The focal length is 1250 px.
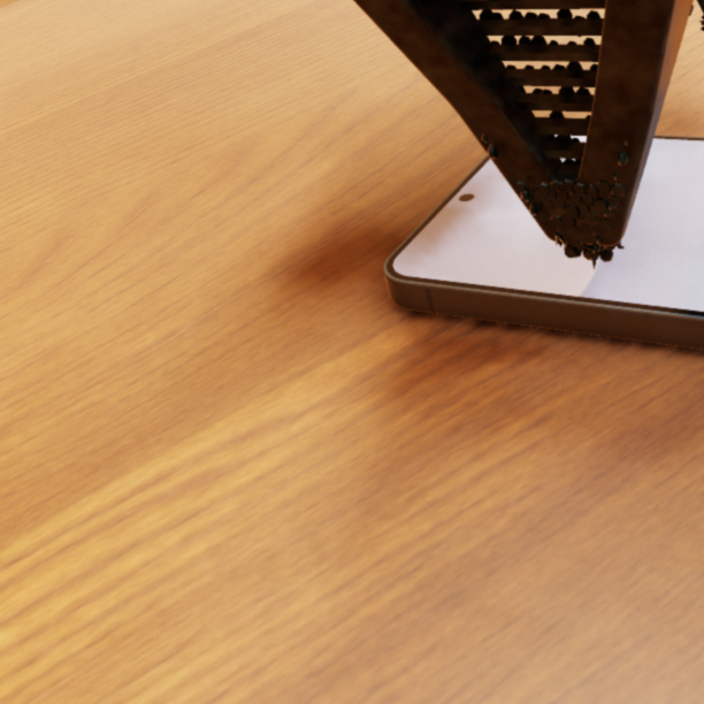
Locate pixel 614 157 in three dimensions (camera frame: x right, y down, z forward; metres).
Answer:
(0.045, -0.034, 0.213)

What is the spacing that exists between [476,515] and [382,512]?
18 mm

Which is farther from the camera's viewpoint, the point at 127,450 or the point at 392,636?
the point at 127,450

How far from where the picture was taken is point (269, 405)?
0.266 metres

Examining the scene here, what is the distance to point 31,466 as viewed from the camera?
10.55 inches

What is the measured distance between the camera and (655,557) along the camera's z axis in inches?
8.03

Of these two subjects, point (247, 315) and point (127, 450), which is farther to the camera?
point (247, 315)

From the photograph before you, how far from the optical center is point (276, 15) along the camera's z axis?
485 millimetres

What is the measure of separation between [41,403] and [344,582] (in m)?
0.103

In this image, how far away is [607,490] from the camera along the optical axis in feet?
0.721

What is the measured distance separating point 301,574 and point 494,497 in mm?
37

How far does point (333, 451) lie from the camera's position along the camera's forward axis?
0.813 feet

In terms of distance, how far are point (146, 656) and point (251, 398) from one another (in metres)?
0.071

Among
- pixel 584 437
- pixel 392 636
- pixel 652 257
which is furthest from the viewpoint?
pixel 652 257

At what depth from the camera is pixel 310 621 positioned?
21.1 cm

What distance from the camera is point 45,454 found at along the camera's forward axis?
0.270 m

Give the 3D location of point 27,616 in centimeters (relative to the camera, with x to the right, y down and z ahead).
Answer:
(-5.8, 4.7, 22.9)

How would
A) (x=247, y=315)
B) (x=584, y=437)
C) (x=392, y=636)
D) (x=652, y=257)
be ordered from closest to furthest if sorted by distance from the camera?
(x=392, y=636)
(x=584, y=437)
(x=652, y=257)
(x=247, y=315)

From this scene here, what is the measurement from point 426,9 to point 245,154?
0.178m

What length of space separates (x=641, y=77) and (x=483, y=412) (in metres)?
0.078

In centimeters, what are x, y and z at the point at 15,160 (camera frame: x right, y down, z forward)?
(-11.0, -6.3, 41.7)

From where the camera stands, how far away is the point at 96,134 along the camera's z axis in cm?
42.1

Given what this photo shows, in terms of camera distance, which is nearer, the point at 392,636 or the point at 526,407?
the point at 392,636
